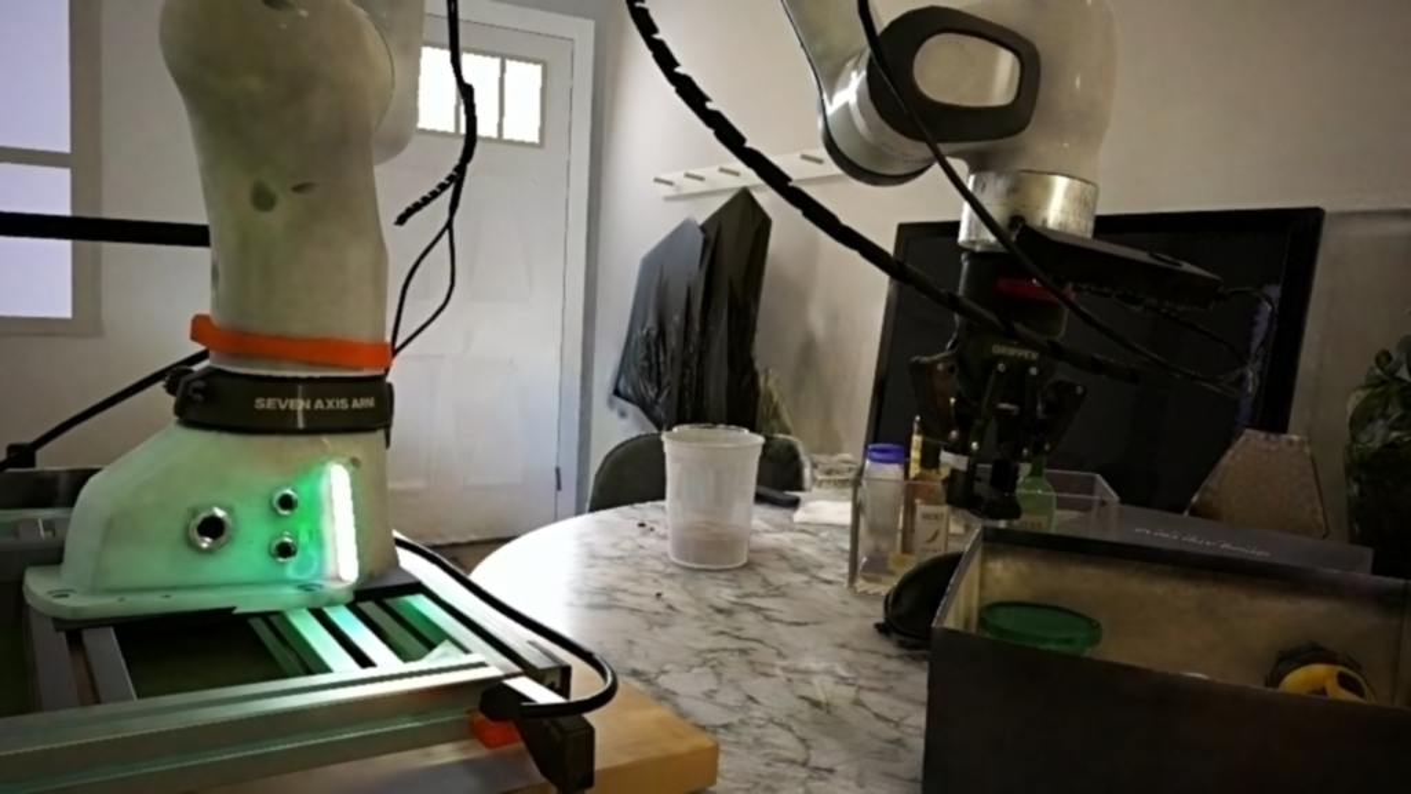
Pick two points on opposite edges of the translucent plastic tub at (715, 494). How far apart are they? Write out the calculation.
Real span: about 9.8 cm
Edge pixels: (665, 499), (753, 499)
Apparent span = 753 - 665 = 88 px
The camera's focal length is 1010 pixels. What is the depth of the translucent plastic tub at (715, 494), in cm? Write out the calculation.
Distance from the camera = focal length * real span / apparent span = 1010 * 9.8 / 88 = 112.5 cm
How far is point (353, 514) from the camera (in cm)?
64.9
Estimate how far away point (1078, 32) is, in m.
0.66
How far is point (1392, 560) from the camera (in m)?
1.31
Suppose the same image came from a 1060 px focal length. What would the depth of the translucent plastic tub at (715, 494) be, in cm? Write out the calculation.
Distance from the camera = focal length * real span / apparent span = 1060 * 9.8 / 88 = 118.0 cm
